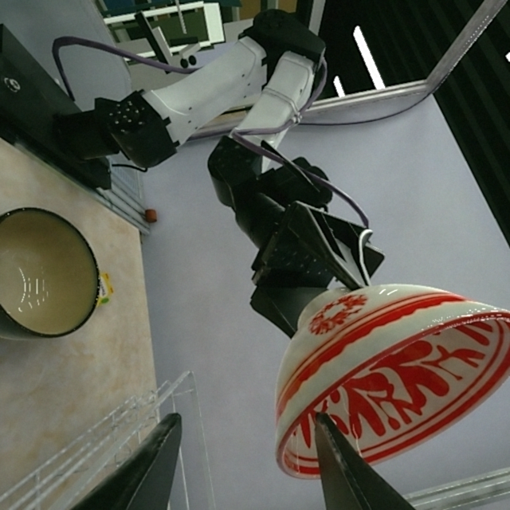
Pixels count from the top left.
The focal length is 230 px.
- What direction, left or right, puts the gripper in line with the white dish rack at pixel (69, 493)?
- left
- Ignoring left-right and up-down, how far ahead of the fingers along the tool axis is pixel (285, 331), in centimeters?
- approx. 6.4 centimeters
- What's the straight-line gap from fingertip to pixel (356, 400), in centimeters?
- approx. 8.1 centimeters
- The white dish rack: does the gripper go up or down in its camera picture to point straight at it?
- down
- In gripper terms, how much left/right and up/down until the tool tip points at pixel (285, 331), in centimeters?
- right 2.6 centimeters, up 3.5 centimeters
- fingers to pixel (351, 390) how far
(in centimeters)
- approx. 7.9 centimeters
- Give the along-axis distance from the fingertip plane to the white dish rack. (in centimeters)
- approx. 4.3 centimeters
